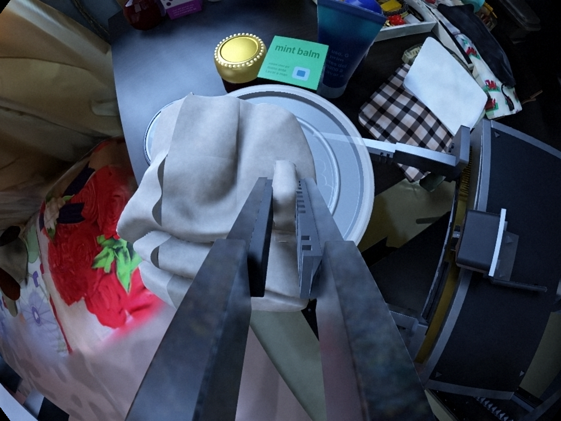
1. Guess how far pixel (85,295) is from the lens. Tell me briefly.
Seen from the camera, pixel (85,295) lies at a depth of 43.9 centimetres.
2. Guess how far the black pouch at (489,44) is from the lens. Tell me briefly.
Seen from the camera, the black pouch at (489,44) lies at a depth of 19.0 centimetres.
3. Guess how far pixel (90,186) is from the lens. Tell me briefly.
Seen from the camera, pixel (90,186) lies at a depth of 46.0 centimetres.
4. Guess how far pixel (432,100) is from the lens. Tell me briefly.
Seen from the camera, pixel (432,100) lies at a depth of 21.0 centimetres.
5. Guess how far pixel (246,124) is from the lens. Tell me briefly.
Seen from the camera, pixel (246,124) lies at a depth of 10.5 centimetres.
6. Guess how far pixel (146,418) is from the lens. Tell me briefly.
Seen from the camera, pixel (146,418) lies at a depth of 1.3 centimetres.
